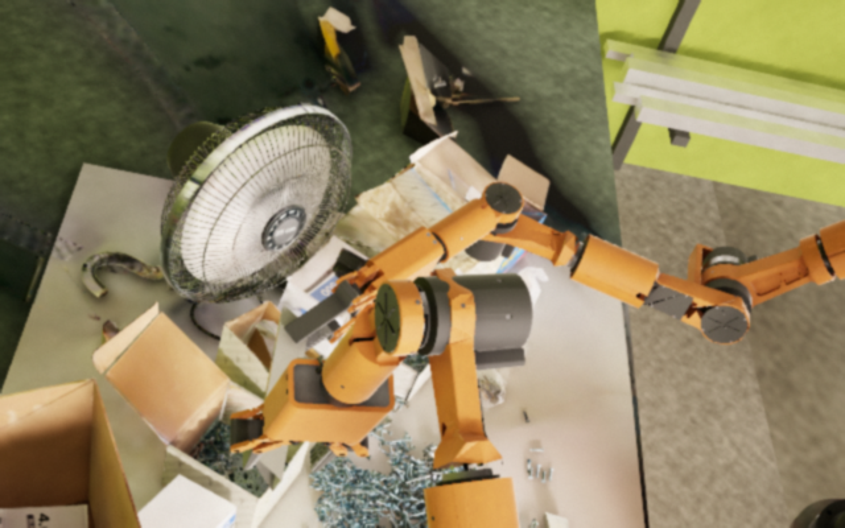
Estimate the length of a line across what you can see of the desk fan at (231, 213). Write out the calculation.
Actual size: about 29.4 cm
Opposite edges: (175, 291), (311, 105)
Apparent size = sqrt((311 - 175)^2 + (291 - 105)^2) = 230 px
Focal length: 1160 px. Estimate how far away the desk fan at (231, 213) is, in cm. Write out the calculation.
Distance = focal length * actual size / apparent size = 1160 * 29.4 / 230 = 148.3 cm
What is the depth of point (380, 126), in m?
2.03
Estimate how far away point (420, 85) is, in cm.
201.1
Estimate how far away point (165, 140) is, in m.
1.88
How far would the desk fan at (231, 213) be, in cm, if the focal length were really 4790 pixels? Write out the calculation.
Distance = focal length * actual size / apparent size = 4790 * 29.4 / 230 = 612.3 cm
